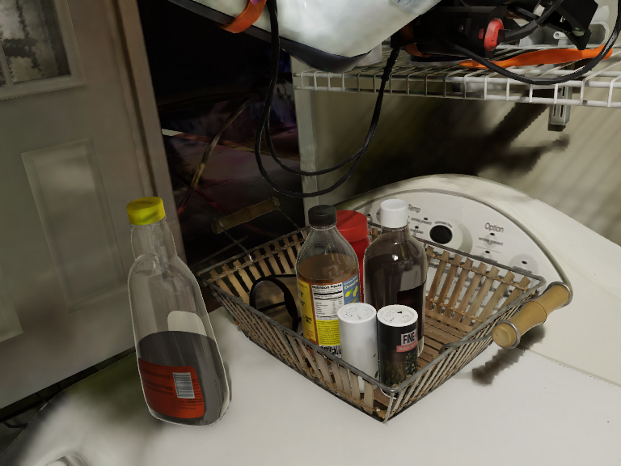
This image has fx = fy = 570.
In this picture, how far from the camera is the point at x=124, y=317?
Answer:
199.0 cm
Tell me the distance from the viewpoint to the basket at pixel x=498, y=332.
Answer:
46.4 cm
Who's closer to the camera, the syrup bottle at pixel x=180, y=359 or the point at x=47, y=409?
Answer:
The syrup bottle at pixel x=180, y=359
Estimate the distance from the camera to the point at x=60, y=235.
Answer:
177.7 cm
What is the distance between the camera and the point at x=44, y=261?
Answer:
176.2 cm
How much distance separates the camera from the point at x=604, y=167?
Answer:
87.6 cm
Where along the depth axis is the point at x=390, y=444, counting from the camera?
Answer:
55.2 cm
